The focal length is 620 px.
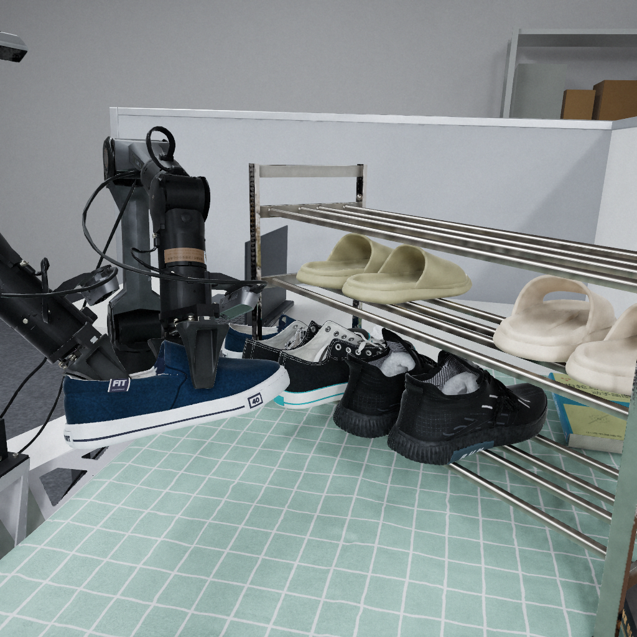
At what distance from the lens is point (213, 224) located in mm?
2058

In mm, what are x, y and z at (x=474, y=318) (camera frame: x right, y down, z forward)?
(434, 1, 1719)

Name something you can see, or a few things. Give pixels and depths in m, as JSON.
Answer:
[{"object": "navy blue slip-on shoe", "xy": [241, 380], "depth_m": 0.711}, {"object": "black sneaker", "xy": [422, 413], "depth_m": 0.732}, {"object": "metal shoe rack", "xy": [624, 529], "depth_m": 0.531}]

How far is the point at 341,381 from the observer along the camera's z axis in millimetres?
896

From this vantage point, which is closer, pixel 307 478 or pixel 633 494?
pixel 633 494

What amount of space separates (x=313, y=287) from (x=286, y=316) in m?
0.768

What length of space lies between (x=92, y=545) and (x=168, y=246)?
0.345m

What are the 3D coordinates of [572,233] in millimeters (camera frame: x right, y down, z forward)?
(742, -248, 1811)

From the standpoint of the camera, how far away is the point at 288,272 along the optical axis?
6.693 ft

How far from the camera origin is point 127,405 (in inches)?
25.65

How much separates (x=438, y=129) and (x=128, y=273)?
1142 mm

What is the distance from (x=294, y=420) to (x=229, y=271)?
3.794 ft

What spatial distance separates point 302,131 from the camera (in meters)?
1.913

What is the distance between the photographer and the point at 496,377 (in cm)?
122.9

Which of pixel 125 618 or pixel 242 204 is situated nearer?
pixel 125 618

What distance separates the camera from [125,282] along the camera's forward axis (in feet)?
3.433

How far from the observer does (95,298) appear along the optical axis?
0.722 metres

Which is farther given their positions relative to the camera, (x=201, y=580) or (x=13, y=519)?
(x=13, y=519)
